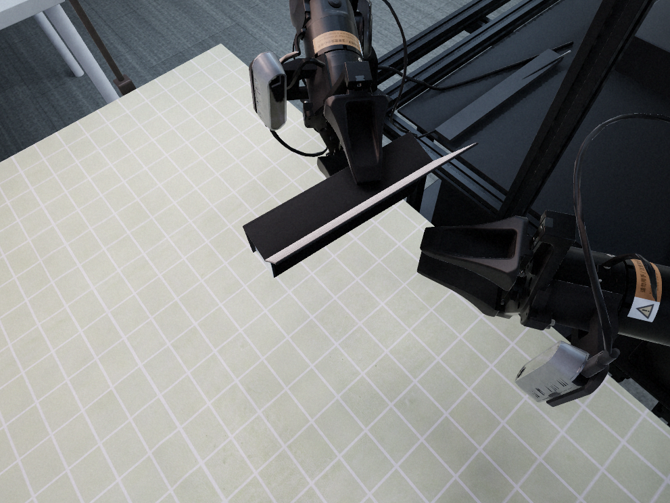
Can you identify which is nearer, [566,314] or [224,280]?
[566,314]

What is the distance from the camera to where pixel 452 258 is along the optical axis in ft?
1.017

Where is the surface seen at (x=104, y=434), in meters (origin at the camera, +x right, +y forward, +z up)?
(-0.264, 0.477, -0.209)

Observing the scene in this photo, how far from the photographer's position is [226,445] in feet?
1.519

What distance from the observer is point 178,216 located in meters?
0.620

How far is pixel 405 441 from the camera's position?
17.83 inches

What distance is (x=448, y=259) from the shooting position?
1.027ft

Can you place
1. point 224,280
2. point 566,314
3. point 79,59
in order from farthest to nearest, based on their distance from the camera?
point 79,59 > point 224,280 > point 566,314

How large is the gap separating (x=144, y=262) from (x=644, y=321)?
0.568 m

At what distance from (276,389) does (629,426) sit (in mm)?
389

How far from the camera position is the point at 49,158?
2.278 feet

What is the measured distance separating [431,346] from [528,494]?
0.569ft

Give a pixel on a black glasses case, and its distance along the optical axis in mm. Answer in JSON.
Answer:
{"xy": [309, 223], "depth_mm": 332}

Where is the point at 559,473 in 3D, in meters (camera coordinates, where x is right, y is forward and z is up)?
(0.232, 0.429, -0.229)

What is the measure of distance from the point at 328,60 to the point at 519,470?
45.6 cm

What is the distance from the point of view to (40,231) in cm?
62.2

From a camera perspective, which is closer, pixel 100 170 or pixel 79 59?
pixel 100 170

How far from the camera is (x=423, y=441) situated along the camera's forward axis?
0.452 meters
